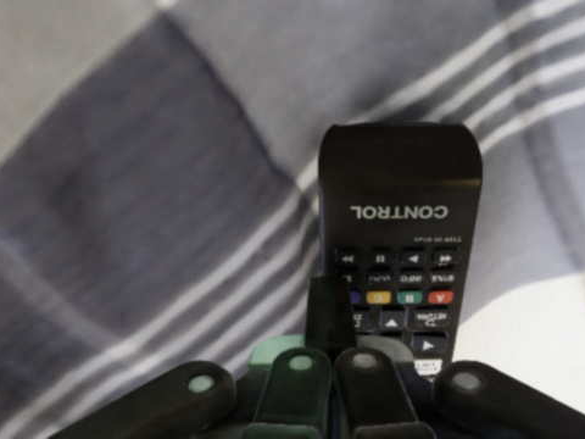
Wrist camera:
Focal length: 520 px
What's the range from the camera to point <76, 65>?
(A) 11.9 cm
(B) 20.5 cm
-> A
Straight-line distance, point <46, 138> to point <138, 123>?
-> 2.1 cm
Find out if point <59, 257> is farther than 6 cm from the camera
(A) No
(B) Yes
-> B
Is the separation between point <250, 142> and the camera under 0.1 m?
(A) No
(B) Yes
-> A
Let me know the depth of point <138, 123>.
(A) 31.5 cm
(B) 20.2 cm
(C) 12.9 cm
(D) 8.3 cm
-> C
